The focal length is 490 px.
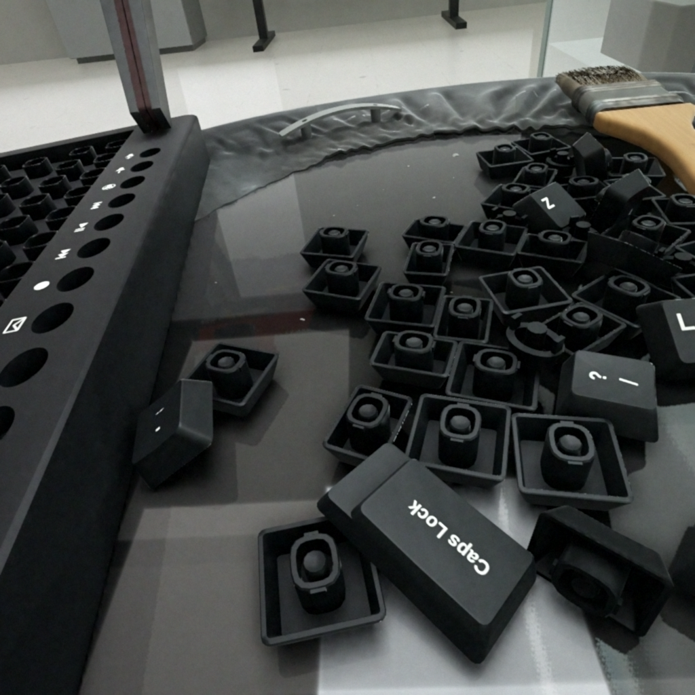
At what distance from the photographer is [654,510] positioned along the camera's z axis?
84 mm

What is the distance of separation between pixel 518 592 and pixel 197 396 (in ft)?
0.220

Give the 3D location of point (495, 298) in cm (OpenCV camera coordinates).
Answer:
(3.7, -1.2, 12.3)

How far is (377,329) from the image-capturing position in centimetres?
12.4

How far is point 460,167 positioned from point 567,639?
7.20 inches

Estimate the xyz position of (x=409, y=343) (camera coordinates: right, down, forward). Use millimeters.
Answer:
(14, -1, 109)

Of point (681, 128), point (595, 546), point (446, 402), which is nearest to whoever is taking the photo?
point (595, 546)

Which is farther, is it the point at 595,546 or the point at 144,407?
the point at 144,407

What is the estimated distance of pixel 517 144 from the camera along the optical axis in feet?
0.681

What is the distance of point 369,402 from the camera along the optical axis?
0.098 metres

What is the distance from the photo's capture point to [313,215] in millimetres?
187

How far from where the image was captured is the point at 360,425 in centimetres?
9.2

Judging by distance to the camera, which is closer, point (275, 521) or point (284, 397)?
point (275, 521)

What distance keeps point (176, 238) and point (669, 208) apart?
0.155m

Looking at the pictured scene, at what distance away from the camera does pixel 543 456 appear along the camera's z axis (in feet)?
0.288

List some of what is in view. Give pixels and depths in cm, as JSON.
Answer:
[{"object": "black keycap", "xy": [482, 598], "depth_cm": 6.7}, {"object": "slash keycap", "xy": [589, 385], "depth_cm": 9.4}, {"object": "grey metal bar", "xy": [305, 125], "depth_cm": 24.7}]

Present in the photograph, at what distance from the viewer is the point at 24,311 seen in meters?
0.109

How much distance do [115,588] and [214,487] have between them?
23 millimetres
